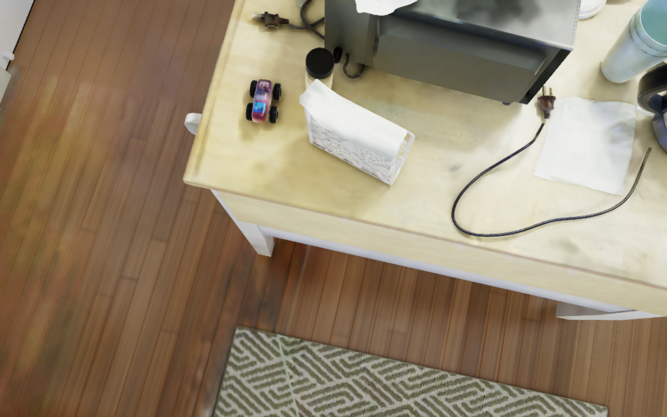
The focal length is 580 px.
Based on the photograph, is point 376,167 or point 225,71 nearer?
point 376,167

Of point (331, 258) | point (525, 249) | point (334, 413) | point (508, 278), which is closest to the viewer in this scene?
point (525, 249)

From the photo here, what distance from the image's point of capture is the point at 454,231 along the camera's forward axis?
954 mm

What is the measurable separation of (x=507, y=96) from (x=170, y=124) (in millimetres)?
1307

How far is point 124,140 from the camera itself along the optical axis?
75.55 inches

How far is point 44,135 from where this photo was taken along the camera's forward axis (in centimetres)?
191.9

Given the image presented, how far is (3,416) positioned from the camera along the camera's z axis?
5.619 ft

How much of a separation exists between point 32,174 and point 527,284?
1564 mm

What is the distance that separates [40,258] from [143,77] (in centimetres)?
67.8

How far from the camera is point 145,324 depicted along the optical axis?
1.782 meters

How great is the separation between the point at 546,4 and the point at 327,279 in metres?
1.170

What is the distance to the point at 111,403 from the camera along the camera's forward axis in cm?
172.6

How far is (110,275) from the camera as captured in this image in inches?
71.44

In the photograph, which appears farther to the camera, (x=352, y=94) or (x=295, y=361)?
(x=295, y=361)

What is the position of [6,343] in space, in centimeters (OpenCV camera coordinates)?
(-99.3, 40.8, 176.1)

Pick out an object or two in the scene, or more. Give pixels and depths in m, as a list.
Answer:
- napkin holder (395, 168): 0.872 m
- toy monster truck (262, 94): 0.946 m
- white napkin (583, 138): 0.993 m

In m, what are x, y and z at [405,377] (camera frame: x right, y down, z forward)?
(0.217, 0.509, 1.750)

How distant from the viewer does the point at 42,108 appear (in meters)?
1.940
